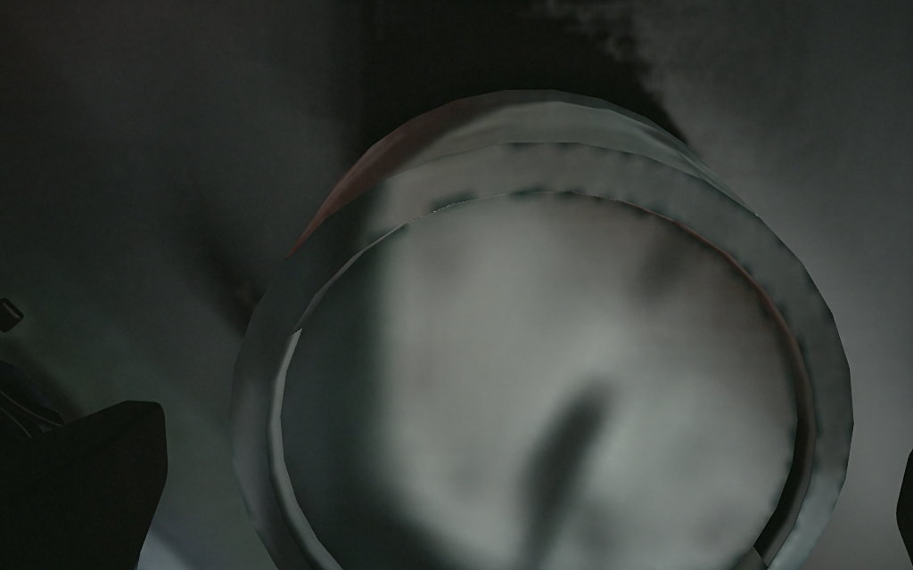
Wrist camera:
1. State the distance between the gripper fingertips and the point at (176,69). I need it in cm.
8.5 centimetres
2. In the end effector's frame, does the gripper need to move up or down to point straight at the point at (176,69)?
up
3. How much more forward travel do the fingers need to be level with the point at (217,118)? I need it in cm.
5.1 centimetres
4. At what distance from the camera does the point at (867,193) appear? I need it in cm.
14.8 centimetres
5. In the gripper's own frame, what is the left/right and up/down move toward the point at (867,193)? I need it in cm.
5.5 centimetres right; 2.1 centimetres up
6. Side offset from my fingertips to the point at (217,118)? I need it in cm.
4.9 centimetres left
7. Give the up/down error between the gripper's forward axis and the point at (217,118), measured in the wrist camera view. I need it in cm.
3.2 centimetres up
